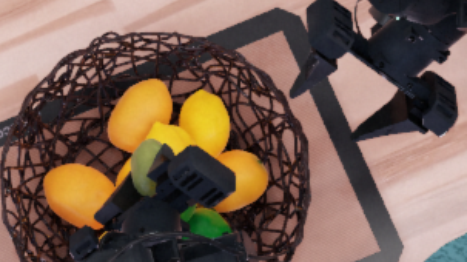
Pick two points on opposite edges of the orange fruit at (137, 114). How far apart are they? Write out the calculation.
Physical span: about 7.6 cm
Edges: (109, 138), (167, 90)
Span in pixels = sqrt((167 - 109)^2 + (138 - 90)^2) = 75 px
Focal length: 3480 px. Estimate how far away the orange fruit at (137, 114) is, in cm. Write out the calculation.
Depth = focal length * physical span / span in pixels = 3480 * 7.6 / 75 = 352.6 cm
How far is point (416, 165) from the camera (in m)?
3.562
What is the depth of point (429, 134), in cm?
356.6
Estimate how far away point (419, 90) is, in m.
3.361
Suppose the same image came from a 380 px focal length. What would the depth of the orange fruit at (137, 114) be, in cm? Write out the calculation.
Depth = focal length * physical span / span in pixels = 380 * 7.6 / 75 = 38.5 cm
